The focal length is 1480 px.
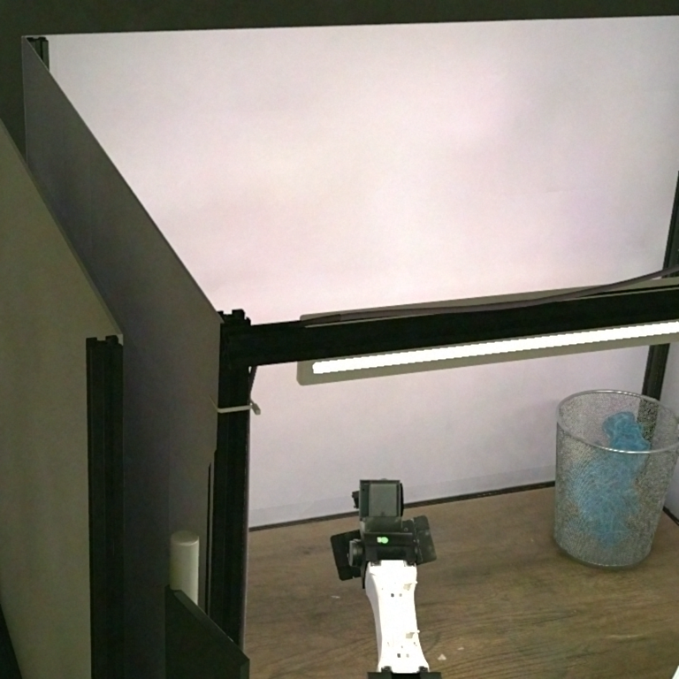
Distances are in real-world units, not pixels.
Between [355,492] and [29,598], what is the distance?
0.513 meters

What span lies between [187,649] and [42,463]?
0.577 metres

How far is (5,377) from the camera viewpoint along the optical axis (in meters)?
2.183

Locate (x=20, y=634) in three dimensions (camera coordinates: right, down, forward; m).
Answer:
(-0.504, 0.466, 2.334)

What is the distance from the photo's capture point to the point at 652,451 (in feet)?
8.441

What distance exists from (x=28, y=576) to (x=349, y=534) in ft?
1.577

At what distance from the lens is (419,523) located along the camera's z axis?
2143 mm

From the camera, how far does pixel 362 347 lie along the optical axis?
1.395 meters

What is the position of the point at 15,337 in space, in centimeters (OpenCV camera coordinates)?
(-44.9, -0.3, 204.7)

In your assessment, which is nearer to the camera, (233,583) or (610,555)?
(233,583)

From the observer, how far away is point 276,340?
135.9 cm

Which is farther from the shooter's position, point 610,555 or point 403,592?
point 610,555

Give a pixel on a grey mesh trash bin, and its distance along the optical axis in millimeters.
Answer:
(627, 555), 2751 millimeters

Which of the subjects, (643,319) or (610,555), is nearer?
(643,319)

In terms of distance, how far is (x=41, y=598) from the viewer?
2080mm

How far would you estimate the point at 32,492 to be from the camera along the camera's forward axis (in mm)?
2052

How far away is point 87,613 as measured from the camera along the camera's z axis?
5.673 ft

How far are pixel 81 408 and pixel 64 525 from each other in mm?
256
